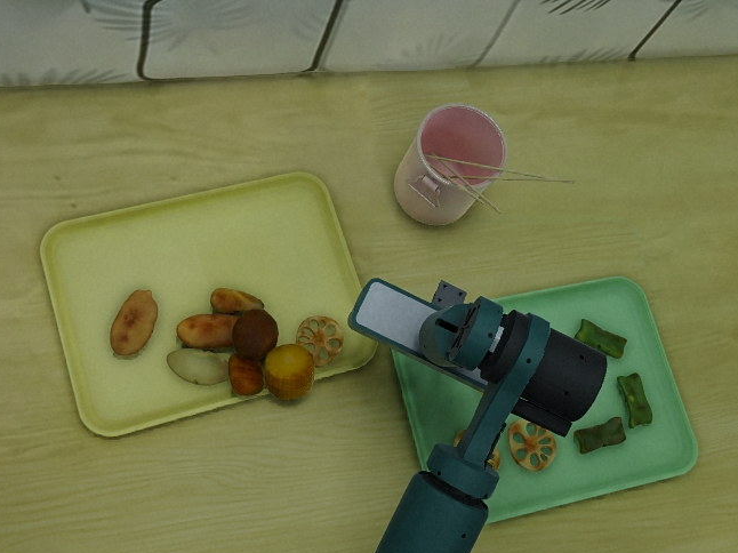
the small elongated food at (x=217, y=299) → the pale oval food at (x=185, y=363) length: 71 millimetres
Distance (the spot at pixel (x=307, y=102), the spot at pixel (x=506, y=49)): 241 millimetres
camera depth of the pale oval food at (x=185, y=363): 931 millimetres
